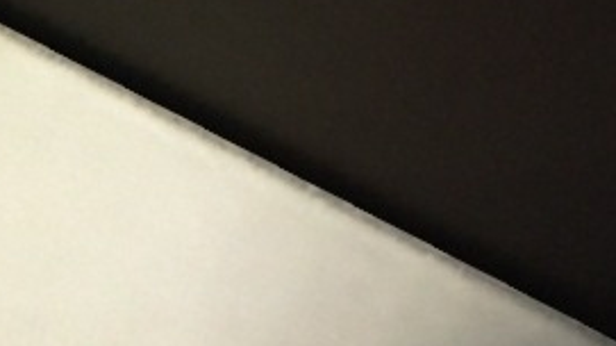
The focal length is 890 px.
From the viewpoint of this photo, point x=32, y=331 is seventeen centimetres away.
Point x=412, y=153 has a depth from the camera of eighteen centimetres.
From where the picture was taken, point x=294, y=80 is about eighteen centimetres away.
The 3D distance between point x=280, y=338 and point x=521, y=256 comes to five centimetres.
